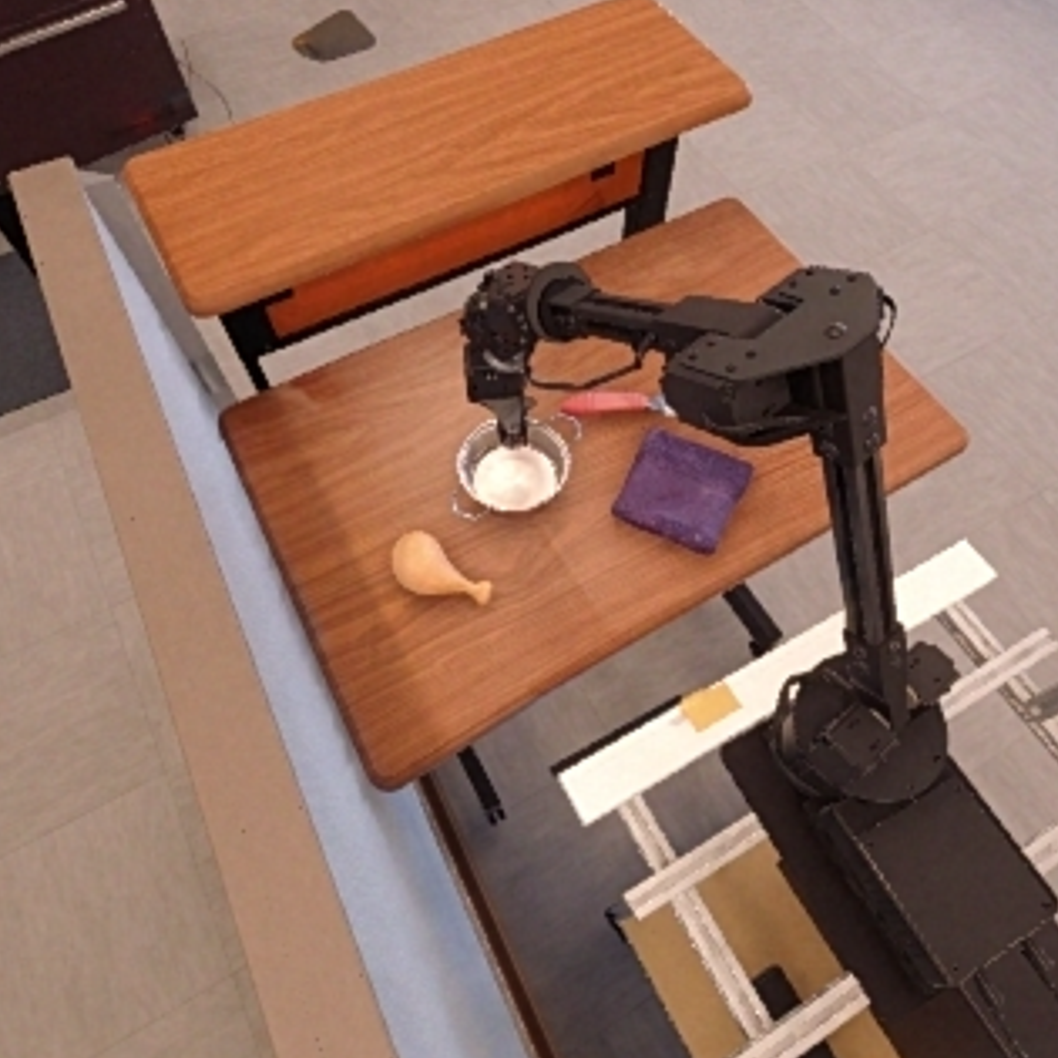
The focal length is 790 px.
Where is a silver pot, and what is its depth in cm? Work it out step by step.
Location: (525, 495)
Endpoints: (457, 466), (566, 466)
Size in pixels = 566 - 457 = 109 px
Real size ≈ 10.0 cm
Distance = focal length · real size / size in pixels = 790 · 10.0 / 109 = 72.5 cm
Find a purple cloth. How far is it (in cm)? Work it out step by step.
Location: (693, 488)
Endpoints: (632, 466), (731, 513)
Size in pixels = √((731 - 632)² + (513 - 466)²) = 110 px
Real size ≈ 9.8 cm
Distance = focal length · real size / size in pixels = 790 · 9.8 / 110 = 70.4 cm
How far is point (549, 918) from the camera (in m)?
1.105
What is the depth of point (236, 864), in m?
0.367
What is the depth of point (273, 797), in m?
0.382
